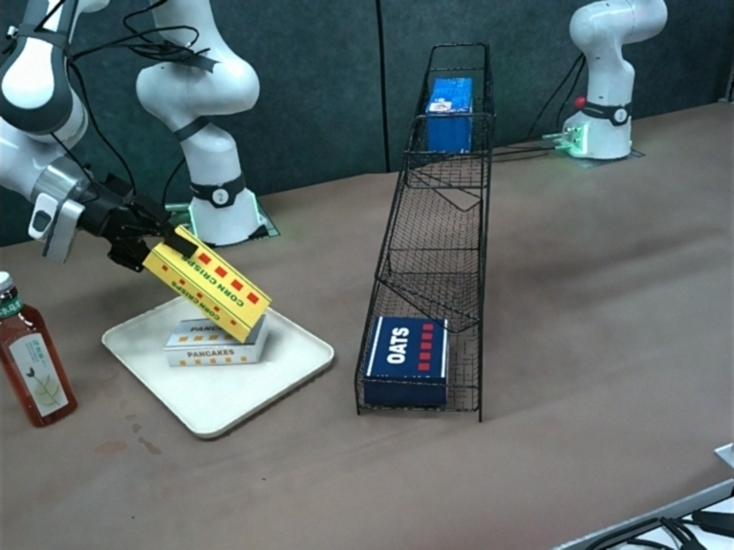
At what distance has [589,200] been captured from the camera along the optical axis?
4.875 feet

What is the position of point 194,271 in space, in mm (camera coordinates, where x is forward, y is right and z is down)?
(985, -272, -5)

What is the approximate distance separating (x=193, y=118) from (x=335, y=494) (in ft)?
2.794

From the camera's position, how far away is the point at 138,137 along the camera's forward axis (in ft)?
5.017

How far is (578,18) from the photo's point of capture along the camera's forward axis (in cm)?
151.2

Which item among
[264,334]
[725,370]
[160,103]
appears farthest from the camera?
[160,103]

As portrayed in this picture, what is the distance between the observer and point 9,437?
0.938 metres

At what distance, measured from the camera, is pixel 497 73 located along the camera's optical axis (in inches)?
70.05

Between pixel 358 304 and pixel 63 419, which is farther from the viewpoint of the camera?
pixel 358 304

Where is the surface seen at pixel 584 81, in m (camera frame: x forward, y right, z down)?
(1.892, 0.658, -0.586)

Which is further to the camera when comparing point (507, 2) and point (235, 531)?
point (507, 2)

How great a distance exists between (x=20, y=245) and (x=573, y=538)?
1380 mm

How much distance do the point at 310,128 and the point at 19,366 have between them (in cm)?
99.6

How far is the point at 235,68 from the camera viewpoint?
1241 millimetres

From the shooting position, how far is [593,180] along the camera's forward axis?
157.8 centimetres

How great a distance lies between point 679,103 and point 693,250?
102.6 centimetres

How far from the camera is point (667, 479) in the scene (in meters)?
0.780
